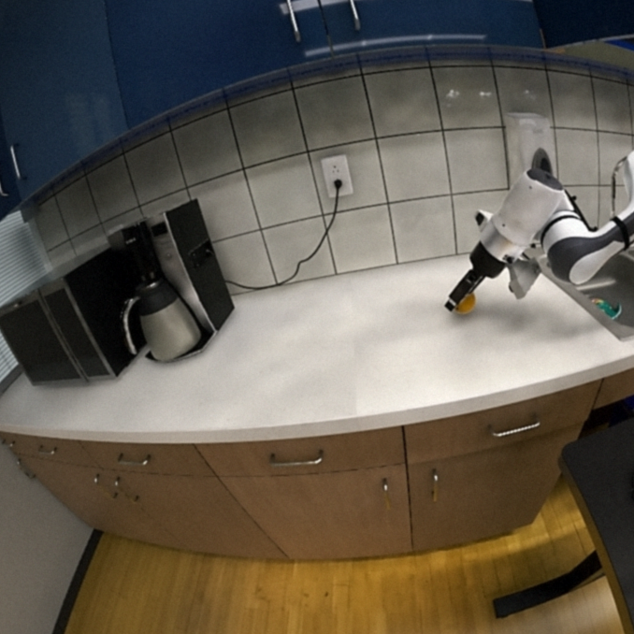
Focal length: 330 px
i need the depth for the low cabinet door @ (91, 495)
Answer in a sentence.
=> The low cabinet door @ (91, 495) has a depth from the camera of 89.9 centimetres.
What depth would a depth sensor at the camera report for the microwave door @ (35, 347)? Answer in a sentence.
=> From the viewpoint of this photo, the microwave door @ (35, 347) is 75.3 centimetres away.
Depth estimate for point (510, 62), please. Answer in a sentence.
=> In this image, the depth of point (510, 62) is roughly 66.3 centimetres.
